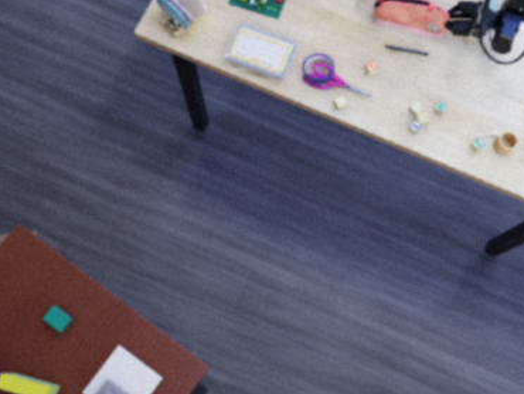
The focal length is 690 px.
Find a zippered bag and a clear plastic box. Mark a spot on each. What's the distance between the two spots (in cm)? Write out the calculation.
Zippered bag: pixel (425, 20), depth ≈ 203.7 cm
Clear plastic box: pixel (275, 64), depth ≈ 198.4 cm
Offset across the image ≈ 46.2 cm
Depth offset = 203.7 - 198.4 = 5.3 cm
Total distance = sqrt(offset across the image^2 + depth offset^2) = sqrt(46.2^2 + 5.3^2) = 46.5 cm
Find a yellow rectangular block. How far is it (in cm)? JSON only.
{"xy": [46, 391], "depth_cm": 172.3}
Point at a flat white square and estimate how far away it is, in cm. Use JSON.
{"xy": [143, 376], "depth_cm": 184.3}
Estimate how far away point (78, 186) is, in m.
2.783
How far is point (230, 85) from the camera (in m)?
2.961
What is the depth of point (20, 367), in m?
1.833
